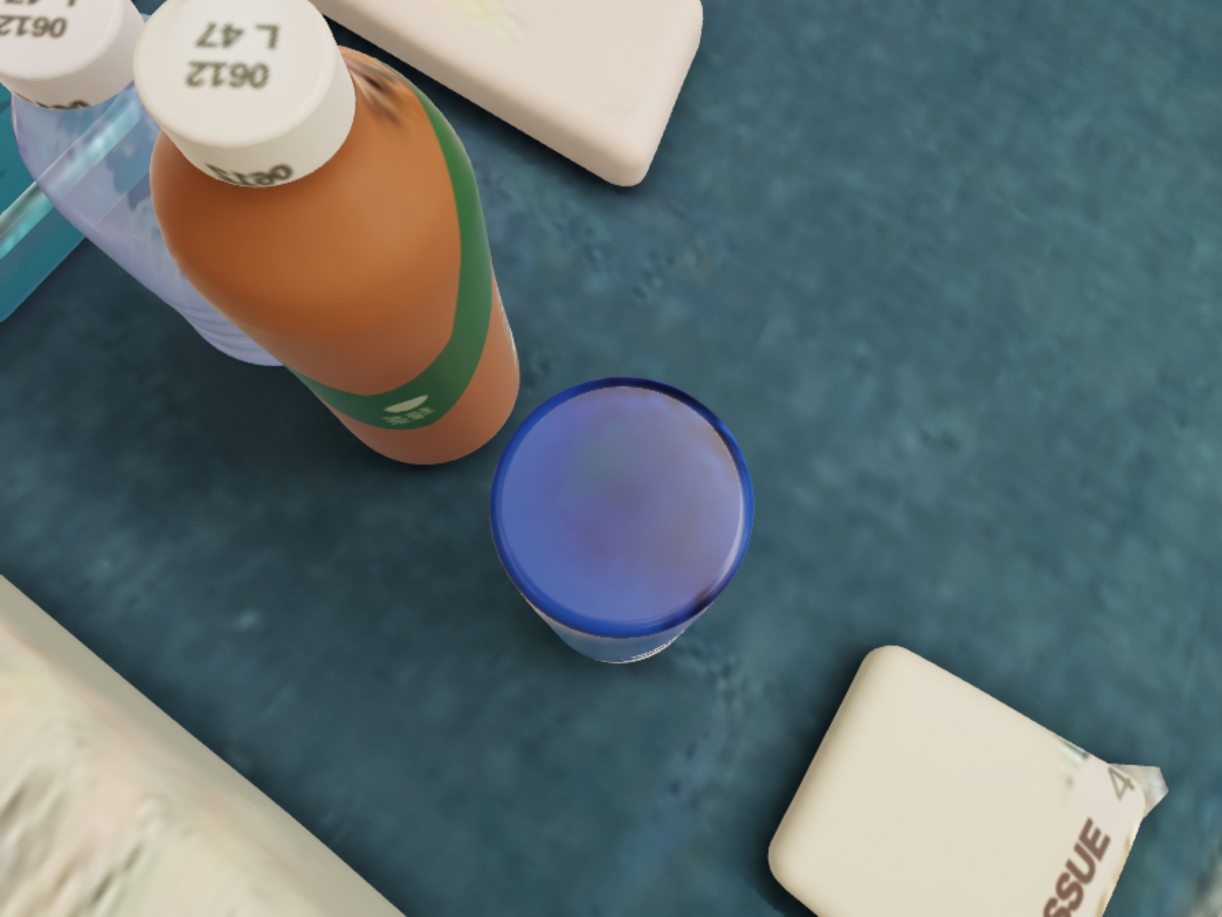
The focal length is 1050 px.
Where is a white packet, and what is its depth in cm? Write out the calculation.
Position in the image: (904, 839)
Edges: (813, 759), (1109, 899)
Size in pixels = √((1109 − 813)² + (899 − 759)²) = 327 px
Physical size ≈ 9.6 cm
Distance = focal length × physical size / size in pixels = 1050 × 9.6 / 327 = 30.8 cm
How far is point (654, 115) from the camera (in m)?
0.37
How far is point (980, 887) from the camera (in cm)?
30.9
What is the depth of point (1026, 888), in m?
0.31
